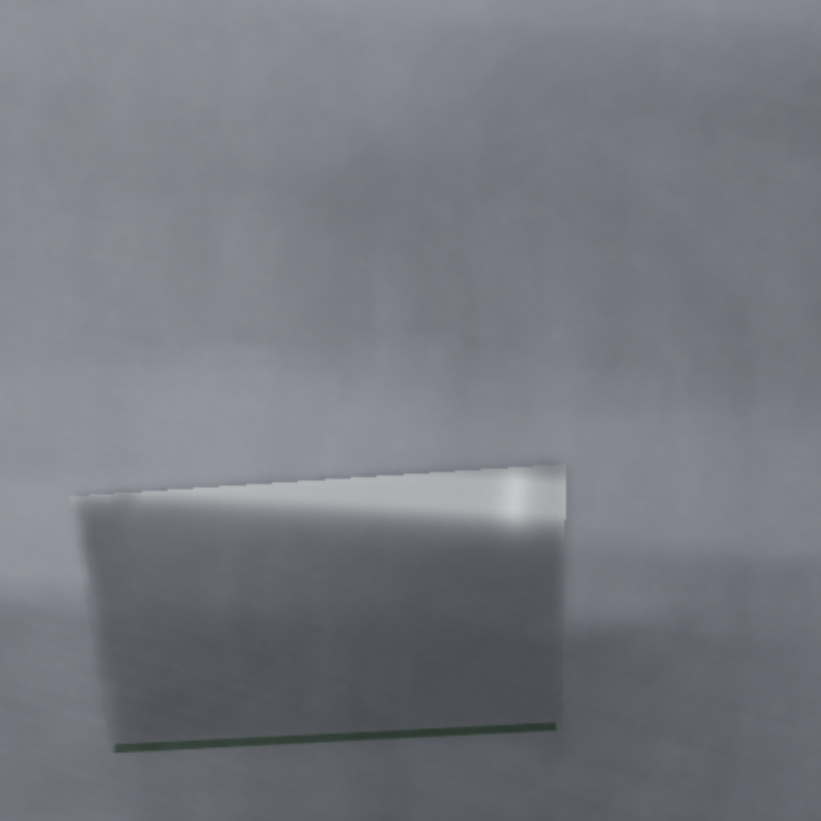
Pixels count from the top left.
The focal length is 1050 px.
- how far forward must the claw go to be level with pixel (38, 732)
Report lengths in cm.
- about 4.6 cm
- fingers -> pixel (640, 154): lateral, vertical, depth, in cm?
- right: 3.2 cm, up: 4.9 cm, forward: 4.9 cm
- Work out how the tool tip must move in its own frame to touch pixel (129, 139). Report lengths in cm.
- left: 2.3 cm, up: 5.0 cm, forward: 4.9 cm
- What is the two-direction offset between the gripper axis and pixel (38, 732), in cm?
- left: 4.0 cm, down: 3.0 cm
